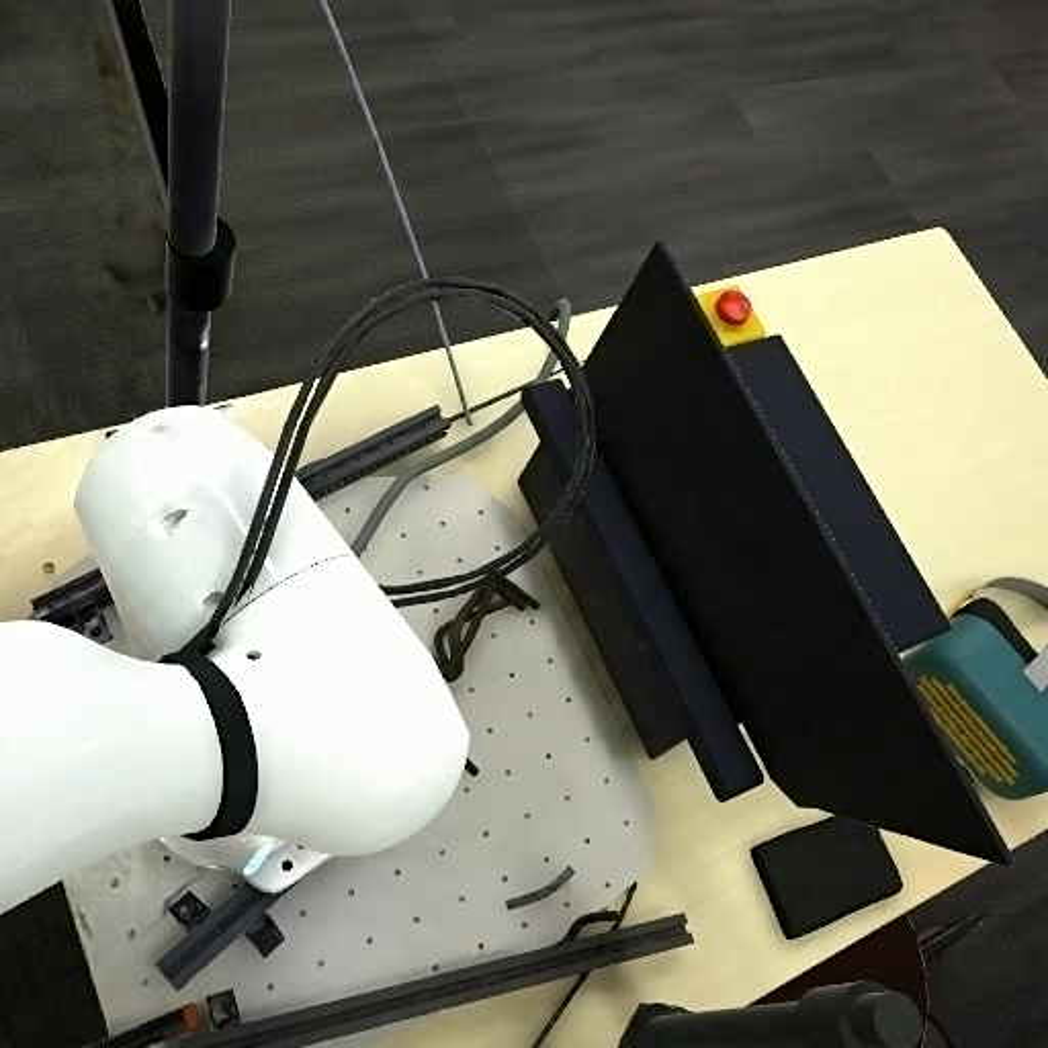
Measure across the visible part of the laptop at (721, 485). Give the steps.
Actual size ≈ 43.2 cm
Edge pixels: (626, 291), (892, 832)
Apparent size = √((892 - 626)² + (832 - 291)²) = 603 px
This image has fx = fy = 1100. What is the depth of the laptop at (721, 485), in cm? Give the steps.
Distance = focal length × actual size / apparent size = 1100 × 43.2 / 603 = 78.8 cm
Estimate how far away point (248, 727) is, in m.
0.47
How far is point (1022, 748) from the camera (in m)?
1.02
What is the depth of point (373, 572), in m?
0.99
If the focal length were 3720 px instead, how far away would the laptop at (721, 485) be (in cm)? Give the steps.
Distance = focal length × actual size / apparent size = 3720 × 43.2 / 603 = 266.5 cm
